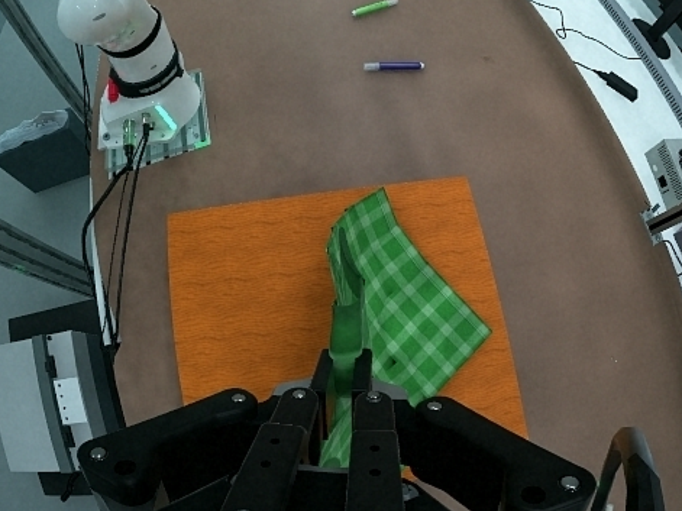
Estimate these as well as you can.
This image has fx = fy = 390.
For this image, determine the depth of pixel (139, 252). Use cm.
Approx. 65.0 cm

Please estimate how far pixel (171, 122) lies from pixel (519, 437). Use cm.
Approx. 72.4 cm

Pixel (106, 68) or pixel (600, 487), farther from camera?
Pixel (106, 68)

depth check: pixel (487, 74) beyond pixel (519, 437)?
Yes

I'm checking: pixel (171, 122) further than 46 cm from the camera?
Yes

